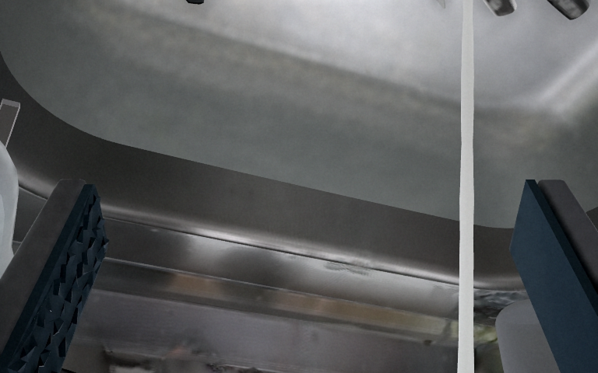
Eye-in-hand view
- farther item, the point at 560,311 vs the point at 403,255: The point at 403,255.
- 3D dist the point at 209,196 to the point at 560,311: 31.1 cm.
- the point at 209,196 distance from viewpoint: 41.4 cm.
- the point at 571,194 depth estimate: 13.7 cm.
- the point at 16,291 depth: 11.3 cm.
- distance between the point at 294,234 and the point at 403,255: 8.1 cm.
